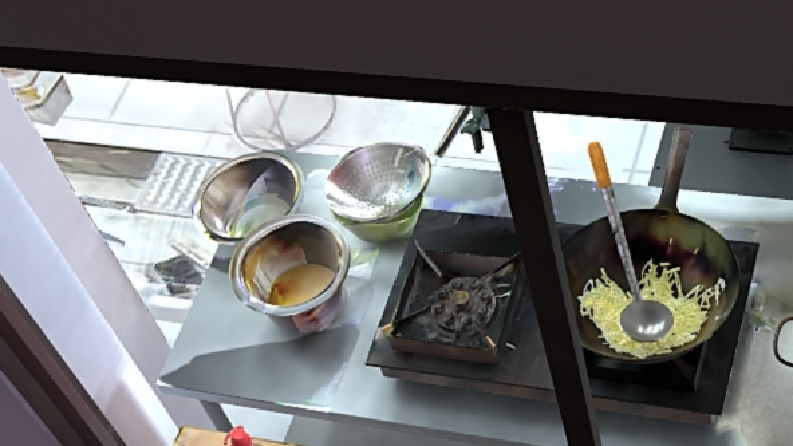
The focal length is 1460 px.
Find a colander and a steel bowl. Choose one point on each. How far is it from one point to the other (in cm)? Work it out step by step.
Colander: pixel (385, 192), depth ≈ 337.2 cm
Steel bowl: pixel (257, 185), depth ≈ 348.9 cm
Gap across the image ≈ 30.7 cm
Depth gap = 348.9 − 337.2 = 11.7 cm
Distance = √(gap across the image² + depth gap²) = √(30.7² + 11.7²) = 32.9 cm
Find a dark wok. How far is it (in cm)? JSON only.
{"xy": [595, 251], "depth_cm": 293.2}
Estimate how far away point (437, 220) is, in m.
3.223
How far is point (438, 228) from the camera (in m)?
3.210
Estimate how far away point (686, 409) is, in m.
2.836
